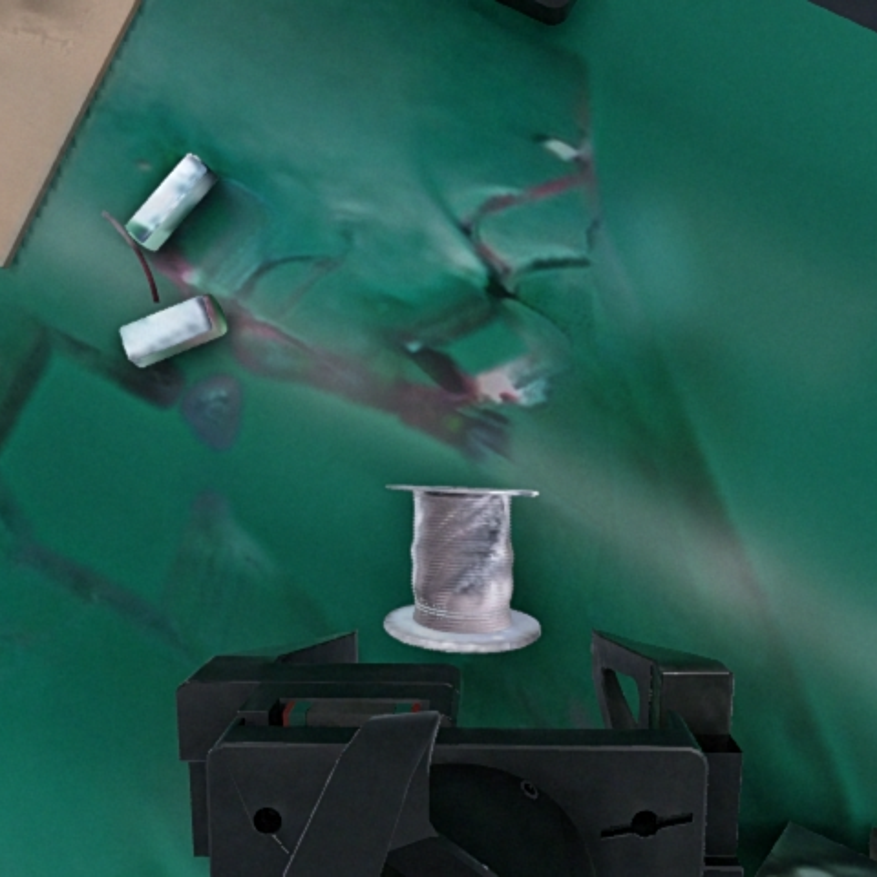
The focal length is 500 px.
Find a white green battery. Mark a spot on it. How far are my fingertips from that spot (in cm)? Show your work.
Where the fingertips would meet: pixel (473, 647), depth ≈ 20.2 cm
White green battery: pixel (185, 179), depth ≈ 24.3 cm
Forward = object depth - fingertip depth = 24.3 - 20.2 = 4.1 cm
Right of the fingertips ≈ -14.0 cm
Down from the fingertips ≈ -20.9 cm
Total distance = sqrt(forward^2 + right^2 + down^2) = sqrt(4.1^2 + (-14.0)^2 + (-20.9)^2) = 25.5 cm
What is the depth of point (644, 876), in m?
0.102
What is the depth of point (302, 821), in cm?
10.1
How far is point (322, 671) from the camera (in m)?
0.123
